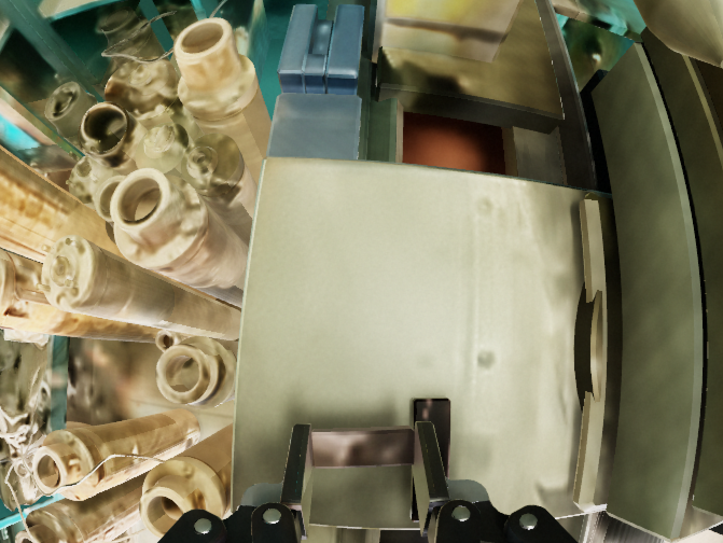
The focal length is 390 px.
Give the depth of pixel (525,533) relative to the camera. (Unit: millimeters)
80 mm
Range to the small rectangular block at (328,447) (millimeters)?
130 mm
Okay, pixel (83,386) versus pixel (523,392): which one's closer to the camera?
pixel (523,392)
